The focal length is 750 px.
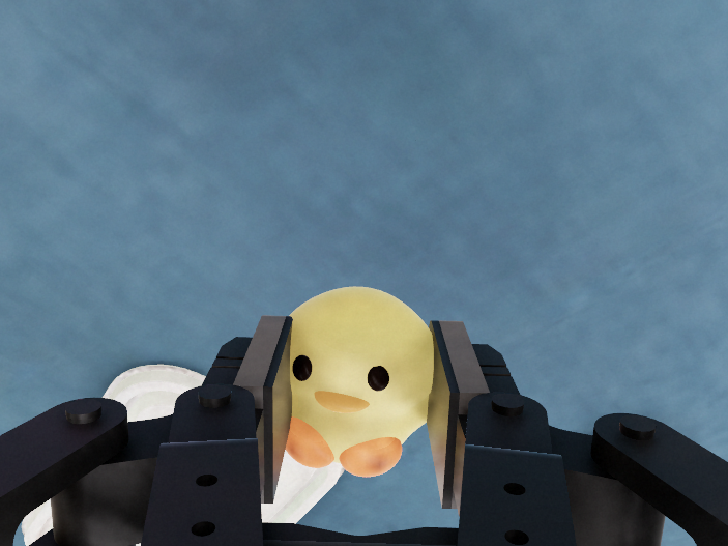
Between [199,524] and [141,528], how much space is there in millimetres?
38

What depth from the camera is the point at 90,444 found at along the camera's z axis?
103 mm

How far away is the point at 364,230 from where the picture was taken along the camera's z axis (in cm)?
29.6

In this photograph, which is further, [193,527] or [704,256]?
[704,256]

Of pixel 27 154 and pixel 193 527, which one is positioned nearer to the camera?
pixel 193 527

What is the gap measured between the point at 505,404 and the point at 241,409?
0.131ft

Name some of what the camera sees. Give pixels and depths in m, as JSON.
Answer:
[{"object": "yellow toy duck", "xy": [341, 358], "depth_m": 0.144}]

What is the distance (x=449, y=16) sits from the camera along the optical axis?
0.243m

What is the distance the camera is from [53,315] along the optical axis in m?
0.326

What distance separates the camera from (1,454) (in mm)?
99

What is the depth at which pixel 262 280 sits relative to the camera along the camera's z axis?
1.024ft

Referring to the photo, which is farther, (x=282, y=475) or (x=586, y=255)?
(x=282, y=475)

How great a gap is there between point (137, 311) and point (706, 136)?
23.7 centimetres

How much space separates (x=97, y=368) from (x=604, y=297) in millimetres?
228

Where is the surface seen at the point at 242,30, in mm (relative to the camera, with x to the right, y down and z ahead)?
(-40, -80, 247)

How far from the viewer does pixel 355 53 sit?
25.1 centimetres

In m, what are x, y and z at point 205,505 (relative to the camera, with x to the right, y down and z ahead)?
(-0.017, 0.025, 0.081)

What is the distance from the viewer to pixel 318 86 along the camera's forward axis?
259 millimetres
